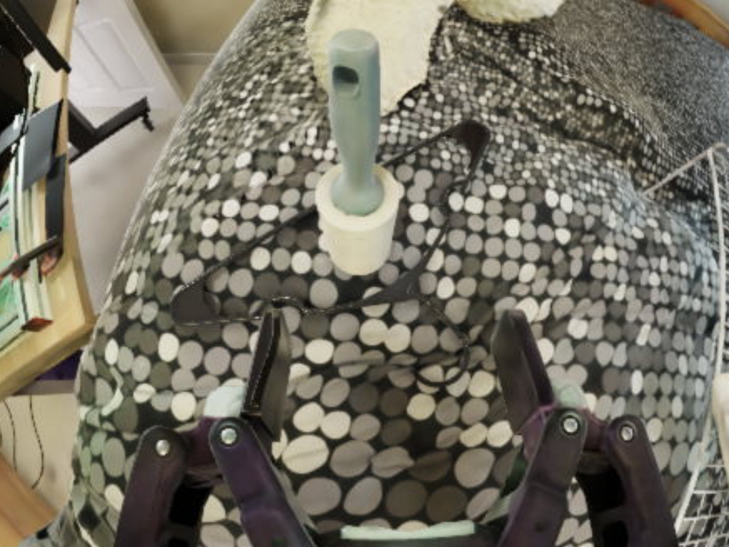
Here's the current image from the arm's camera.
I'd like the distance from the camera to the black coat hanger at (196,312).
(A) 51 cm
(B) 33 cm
B
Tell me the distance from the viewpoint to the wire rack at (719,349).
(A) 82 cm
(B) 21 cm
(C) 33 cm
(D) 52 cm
B
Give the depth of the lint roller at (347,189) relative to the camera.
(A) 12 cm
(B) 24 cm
B
